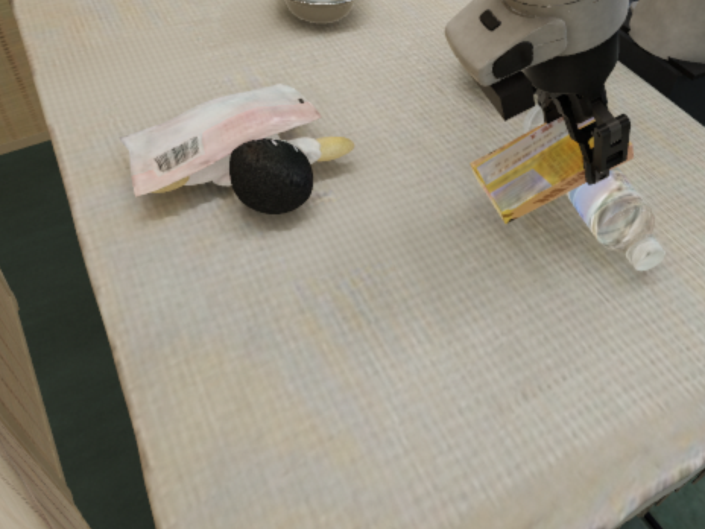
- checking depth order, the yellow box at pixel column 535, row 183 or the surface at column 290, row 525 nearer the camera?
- That's the surface at column 290, row 525.
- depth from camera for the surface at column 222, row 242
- 609 mm from the camera.
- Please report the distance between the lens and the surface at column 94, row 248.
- Roughly 596 mm.
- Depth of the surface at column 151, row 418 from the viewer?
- Somewhere near 494 mm.
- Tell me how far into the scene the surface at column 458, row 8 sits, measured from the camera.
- The surface at column 458, row 8 sits about 915 mm away.
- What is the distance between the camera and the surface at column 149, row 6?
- Around 870 mm.
